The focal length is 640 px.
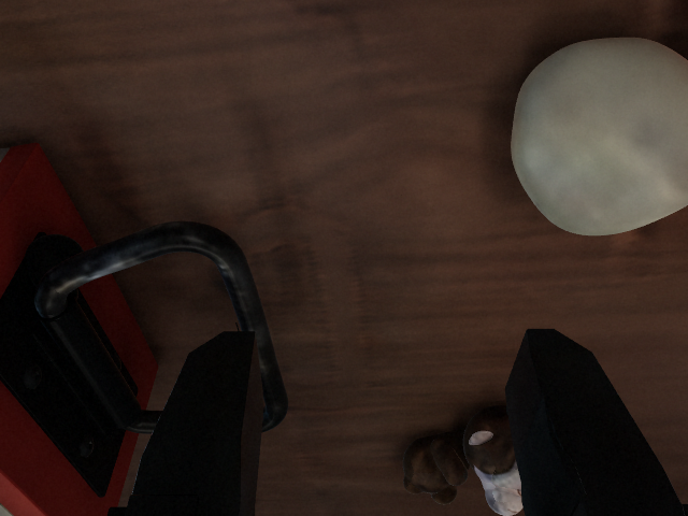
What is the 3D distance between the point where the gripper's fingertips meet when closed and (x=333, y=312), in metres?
0.12

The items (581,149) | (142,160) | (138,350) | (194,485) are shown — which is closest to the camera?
(194,485)

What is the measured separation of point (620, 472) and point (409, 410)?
0.653ft

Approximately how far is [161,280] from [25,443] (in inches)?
3.04

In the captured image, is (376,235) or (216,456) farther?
(376,235)

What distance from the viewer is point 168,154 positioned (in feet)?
0.66

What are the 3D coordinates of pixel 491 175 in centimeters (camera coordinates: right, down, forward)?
(4.6, -2.6, 20.2)

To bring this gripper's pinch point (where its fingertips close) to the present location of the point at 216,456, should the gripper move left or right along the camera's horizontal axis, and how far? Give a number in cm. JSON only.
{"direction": "left", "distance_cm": 3.0}

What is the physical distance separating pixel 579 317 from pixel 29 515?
199mm

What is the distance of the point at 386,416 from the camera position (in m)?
0.30

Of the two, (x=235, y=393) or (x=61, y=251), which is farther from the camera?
(x=61, y=251)

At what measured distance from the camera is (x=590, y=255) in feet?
0.74

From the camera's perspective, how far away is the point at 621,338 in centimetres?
25.5

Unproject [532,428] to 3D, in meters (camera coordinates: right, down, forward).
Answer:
(0.035, 0.031, 0.119)

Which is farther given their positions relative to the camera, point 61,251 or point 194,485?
point 61,251

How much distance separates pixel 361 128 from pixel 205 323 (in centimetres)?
11.1

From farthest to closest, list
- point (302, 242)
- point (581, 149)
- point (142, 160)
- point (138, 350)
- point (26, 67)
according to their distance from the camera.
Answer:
point (138, 350)
point (302, 242)
point (142, 160)
point (26, 67)
point (581, 149)

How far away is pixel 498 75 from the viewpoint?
178 mm

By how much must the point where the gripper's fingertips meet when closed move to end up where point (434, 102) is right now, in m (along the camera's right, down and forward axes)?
(0.017, -0.065, 0.050)

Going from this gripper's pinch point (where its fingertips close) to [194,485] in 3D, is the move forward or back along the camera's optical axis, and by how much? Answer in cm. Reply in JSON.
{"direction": "back", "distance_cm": 3.3}

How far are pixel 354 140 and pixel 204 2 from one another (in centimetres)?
5.7

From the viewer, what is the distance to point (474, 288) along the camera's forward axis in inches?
9.39

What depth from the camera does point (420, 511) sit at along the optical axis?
1.215ft

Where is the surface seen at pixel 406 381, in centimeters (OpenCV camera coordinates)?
(2.7, 5.4, 28.1)

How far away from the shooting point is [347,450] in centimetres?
32.6

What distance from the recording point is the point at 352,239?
22.4 cm

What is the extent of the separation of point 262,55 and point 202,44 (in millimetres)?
16
